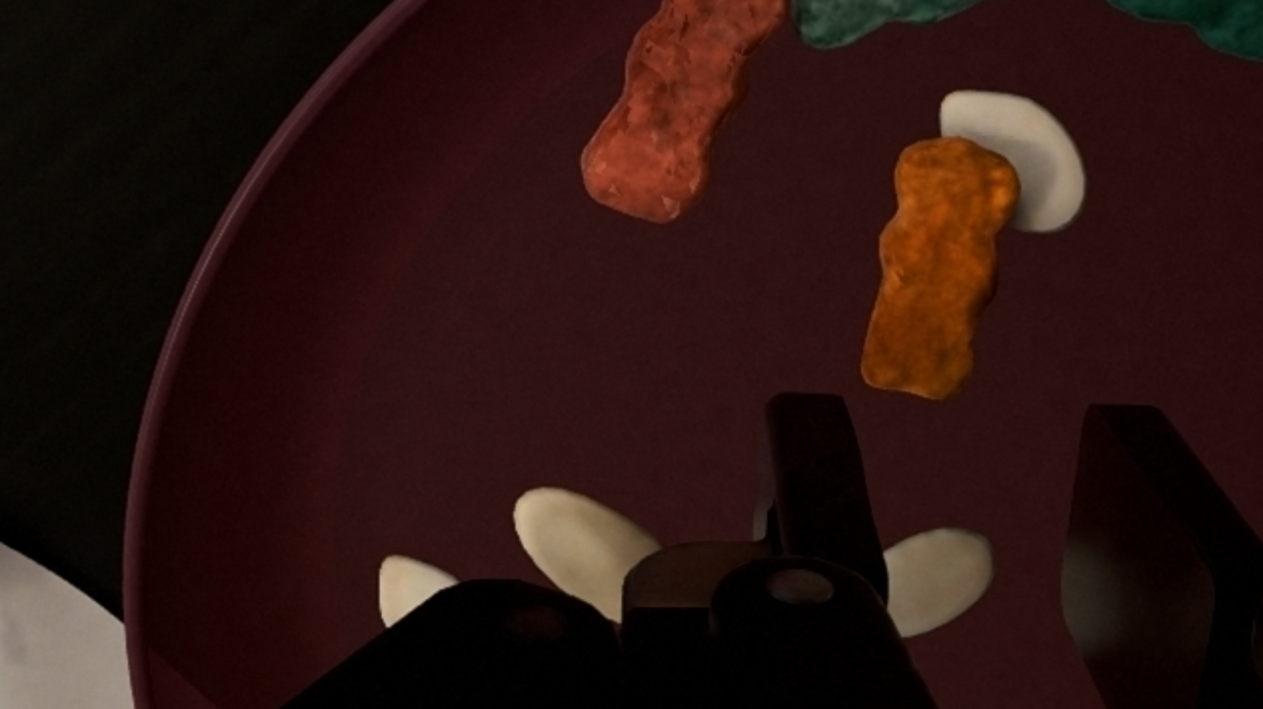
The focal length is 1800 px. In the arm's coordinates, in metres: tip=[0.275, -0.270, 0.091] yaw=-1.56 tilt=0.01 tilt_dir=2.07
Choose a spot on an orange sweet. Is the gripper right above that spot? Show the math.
Orange sweet: at (966, 192)
Where the gripper would land: (911, 391)
Error right in the image ≈ 0.002 m
Error up in the image ≈ 0.023 m
Image right, in the arm's axes = (cos(yaw), sin(yaw)) = (cos(-1.56), sin(-1.56)) = (0.011, -1.000)
Image up, in the arm's axes = (-sin(yaw), cos(yaw)) = (1.000, 0.011)
Move = error right × image right + error up × image up = 0.002 × (0.011, -1.000) + 0.023 × (1.000, 0.011) = (0.023, -0.002) m
New position = tip + move = (0.275, -0.270) + (0.023, -0.002) = (0.298, -0.272) m
Distance to move = √(0.023² + (-0.002)²) = 0.023 m
Lined up (within 0.02 m)? 0.023 ≥ 0.02, so no
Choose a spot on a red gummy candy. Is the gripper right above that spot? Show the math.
Red gummy candy: at (696, 54)
Where the gripper would land: (911, 391)
Error right in the image ≈ -0.026 m
Error up in the image ≈ 0.035 m
Image right, in the arm's axes = (cos(yaw), sin(yaw)) = (cos(-1.56), sin(-1.56)) = (0.011, -1.000)
Image up, in the arm's axes = (-sin(yaw), cos(yaw)) = (1.000, 0.011)
Move = error right × image right + error up × image up = -0.026 × (0.011, -1.000) + 0.035 × (1.000, 0.011) = (0.035, 0.026) m
New position = tip + move = (0.275, -0.270) + (0.035, 0.026) = (0.310, -0.244) m
Distance to move = √(0.035² + 0.026²) = 0.044 m
Lined up (within 0.02 m)? 0.044 ≥ 0.02, so no
